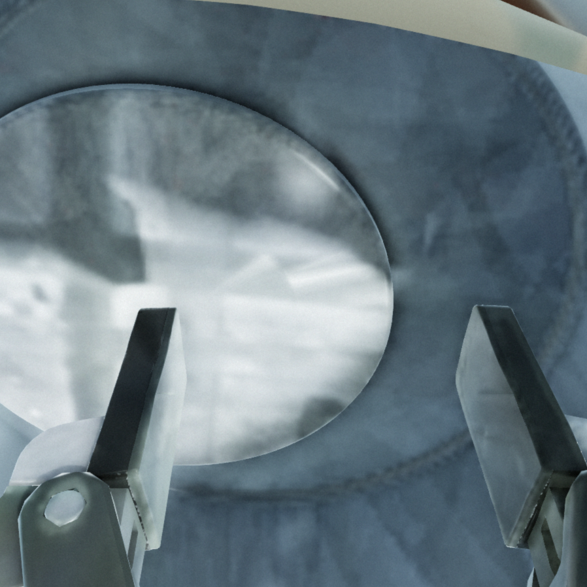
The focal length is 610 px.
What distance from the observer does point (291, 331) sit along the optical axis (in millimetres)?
146

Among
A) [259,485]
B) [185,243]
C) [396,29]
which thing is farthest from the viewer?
[259,485]

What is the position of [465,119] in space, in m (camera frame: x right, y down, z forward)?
(0.034, -0.035, 0.122)

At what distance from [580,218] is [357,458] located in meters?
0.09

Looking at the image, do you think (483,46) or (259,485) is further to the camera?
(259,485)

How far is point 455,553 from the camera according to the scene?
16.3cm

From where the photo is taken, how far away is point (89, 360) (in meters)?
0.15

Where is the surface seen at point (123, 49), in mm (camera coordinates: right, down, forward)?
(-32, -46, 113)

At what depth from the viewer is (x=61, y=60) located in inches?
4.49

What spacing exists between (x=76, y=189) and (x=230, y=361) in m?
0.06

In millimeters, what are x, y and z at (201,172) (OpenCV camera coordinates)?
(-19, -24, 122)

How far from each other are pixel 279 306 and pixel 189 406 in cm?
4.2

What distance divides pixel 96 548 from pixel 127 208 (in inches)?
2.87

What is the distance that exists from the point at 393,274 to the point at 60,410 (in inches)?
3.76

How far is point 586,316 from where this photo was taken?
14.6 cm

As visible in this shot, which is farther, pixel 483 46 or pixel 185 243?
pixel 185 243

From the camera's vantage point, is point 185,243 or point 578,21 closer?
point 578,21

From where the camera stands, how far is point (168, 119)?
0.378ft

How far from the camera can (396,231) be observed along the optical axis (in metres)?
0.14

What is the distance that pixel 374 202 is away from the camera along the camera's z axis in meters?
0.13

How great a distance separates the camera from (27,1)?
0.11m

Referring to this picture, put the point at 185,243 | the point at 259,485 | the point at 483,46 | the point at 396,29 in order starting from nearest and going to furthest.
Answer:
the point at 483,46
the point at 396,29
the point at 185,243
the point at 259,485

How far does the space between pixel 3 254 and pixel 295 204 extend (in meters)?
0.07
